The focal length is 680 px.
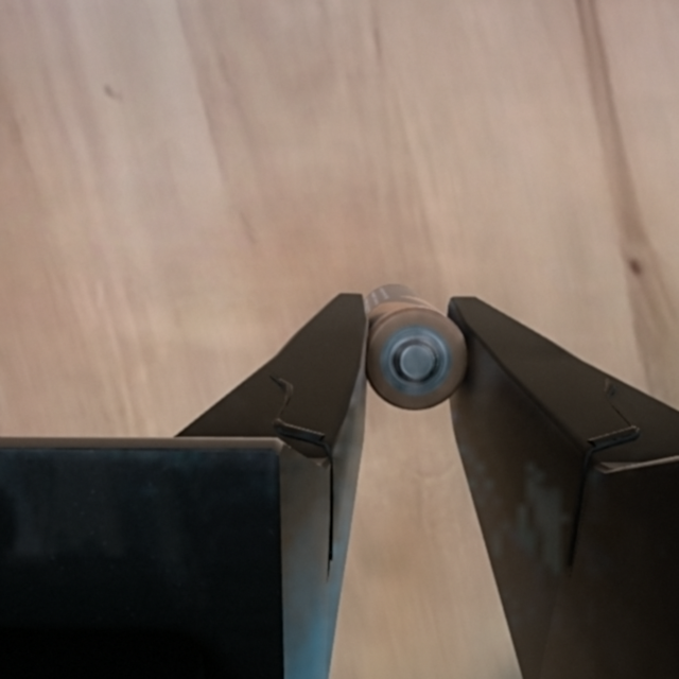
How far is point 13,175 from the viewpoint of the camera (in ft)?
0.565

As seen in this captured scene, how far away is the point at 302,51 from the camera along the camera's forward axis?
0.167m

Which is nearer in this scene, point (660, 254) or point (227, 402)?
point (227, 402)

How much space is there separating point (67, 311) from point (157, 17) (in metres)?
0.077

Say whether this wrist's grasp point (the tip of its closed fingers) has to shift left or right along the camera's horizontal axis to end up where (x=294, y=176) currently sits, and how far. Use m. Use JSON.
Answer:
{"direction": "left", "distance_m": 0.022}

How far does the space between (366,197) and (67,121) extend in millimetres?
77

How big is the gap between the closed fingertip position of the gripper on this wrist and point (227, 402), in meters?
0.048

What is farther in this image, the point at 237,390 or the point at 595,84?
the point at 595,84

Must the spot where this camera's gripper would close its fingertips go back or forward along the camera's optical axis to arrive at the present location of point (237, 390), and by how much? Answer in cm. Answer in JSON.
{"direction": "back", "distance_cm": 3.9}

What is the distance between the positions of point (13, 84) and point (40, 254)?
0.042 meters

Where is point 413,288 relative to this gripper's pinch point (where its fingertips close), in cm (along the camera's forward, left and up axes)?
(6.4, -0.8, 1.1)

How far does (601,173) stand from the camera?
170mm

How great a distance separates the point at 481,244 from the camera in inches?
6.82

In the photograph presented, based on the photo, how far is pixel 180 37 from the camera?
0.167m

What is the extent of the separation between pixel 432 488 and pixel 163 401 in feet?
0.247

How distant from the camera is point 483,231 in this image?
0.173 meters

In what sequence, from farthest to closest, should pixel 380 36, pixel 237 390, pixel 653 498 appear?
pixel 380 36 > pixel 237 390 > pixel 653 498

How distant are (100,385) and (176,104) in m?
0.075

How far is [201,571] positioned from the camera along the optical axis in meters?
0.040

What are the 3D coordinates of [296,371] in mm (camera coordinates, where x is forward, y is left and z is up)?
(77, 5, -4)

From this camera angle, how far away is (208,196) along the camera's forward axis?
172 mm

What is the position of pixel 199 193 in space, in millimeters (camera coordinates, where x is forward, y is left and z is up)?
(172, 35, 37)

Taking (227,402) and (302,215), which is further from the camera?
(302,215)

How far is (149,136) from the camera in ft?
0.559

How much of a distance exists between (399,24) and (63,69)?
8.4cm

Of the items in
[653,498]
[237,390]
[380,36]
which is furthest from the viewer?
[380,36]

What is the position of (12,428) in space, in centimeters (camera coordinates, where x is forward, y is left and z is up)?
(18.2, 8.8, -2.4)
